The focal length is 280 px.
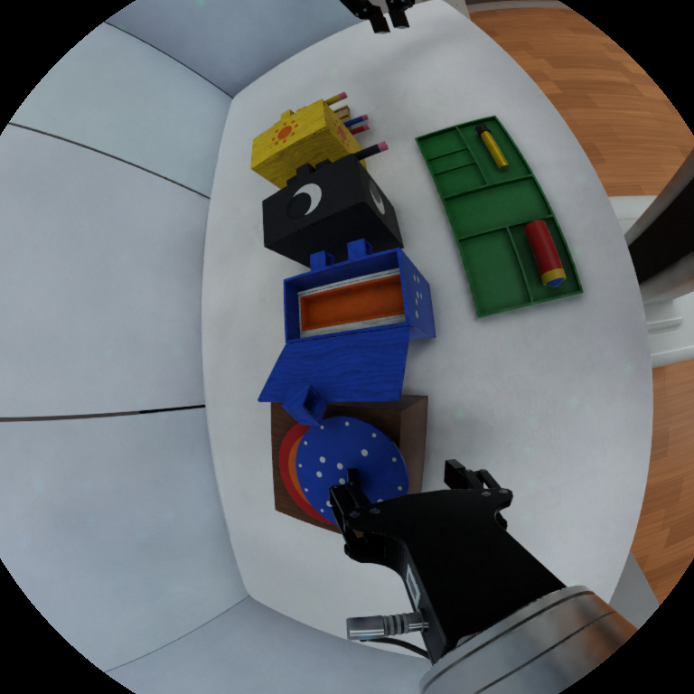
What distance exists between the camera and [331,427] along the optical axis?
195mm

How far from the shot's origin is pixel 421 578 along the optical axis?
68 mm

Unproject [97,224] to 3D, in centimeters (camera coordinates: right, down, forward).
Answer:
(-37.2, -18.2, 27.0)

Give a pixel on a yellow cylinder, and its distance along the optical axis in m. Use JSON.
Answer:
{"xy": [496, 152], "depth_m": 0.215}

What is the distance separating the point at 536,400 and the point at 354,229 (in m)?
0.225

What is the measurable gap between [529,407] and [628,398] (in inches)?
4.29

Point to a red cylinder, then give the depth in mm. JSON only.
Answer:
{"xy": [544, 256], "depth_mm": 190}

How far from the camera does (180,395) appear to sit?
15.41 inches

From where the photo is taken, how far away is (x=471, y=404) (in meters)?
0.240

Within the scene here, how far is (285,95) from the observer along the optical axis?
40.2 centimetres

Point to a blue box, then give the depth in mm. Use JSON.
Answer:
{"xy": [366, 359], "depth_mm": 169}

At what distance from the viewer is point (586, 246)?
0.188 m

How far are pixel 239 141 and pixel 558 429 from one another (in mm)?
707

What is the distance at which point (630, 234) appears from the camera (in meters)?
0.358

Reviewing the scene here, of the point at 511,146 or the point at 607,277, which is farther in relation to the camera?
the point at 511,146

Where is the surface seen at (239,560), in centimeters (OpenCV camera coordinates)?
(-20.0, 39.9, 39.0)

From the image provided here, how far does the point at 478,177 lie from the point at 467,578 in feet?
1.065

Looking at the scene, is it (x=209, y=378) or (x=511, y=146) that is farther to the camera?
(x=209, y=378)

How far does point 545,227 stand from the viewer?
0.189 meters

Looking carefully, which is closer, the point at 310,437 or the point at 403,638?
the point at 310,437
